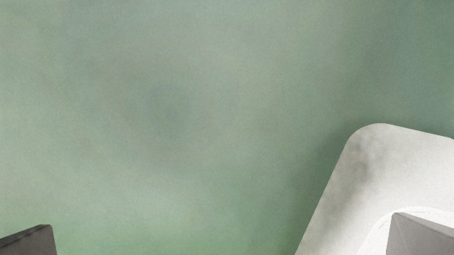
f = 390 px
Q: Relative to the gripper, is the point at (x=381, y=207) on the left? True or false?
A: False.
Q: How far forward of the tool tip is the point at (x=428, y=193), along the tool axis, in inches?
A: Approx. 13.0 in.
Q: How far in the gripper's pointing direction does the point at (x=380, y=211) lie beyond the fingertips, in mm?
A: Approx. 324 mm.
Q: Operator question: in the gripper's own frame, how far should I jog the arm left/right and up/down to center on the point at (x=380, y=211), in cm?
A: Right: 18.9 cm and down: 19.7 cm.
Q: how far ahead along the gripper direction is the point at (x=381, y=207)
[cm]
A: Approx. 32.7 cm.
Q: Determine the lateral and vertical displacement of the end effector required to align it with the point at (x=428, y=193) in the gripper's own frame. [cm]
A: Right: 24.8 cm and down: 17.6 cm.
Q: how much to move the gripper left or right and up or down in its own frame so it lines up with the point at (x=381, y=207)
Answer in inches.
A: Right: 7.5 in and down: 7.6 in.
